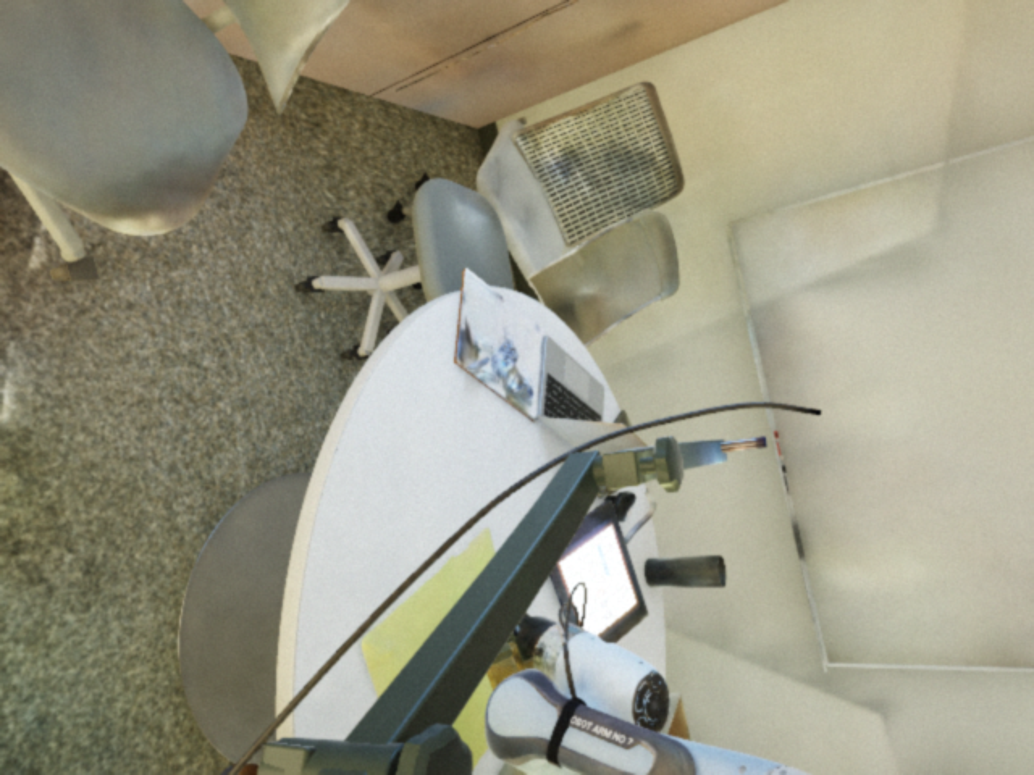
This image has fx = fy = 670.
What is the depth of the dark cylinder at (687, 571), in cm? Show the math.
Real size ≈ 21.4 cm
Edge pixels: (645, 571), (725, 571)
Size in the image = 725 − 645 = 80 px
Distance = focal length × real size ÷ size in the image = 670 × 21.4 ÷ 80 = 179.2 cm
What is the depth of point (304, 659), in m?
0.807
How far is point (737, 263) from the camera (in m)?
2.534
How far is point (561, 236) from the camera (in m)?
2.352
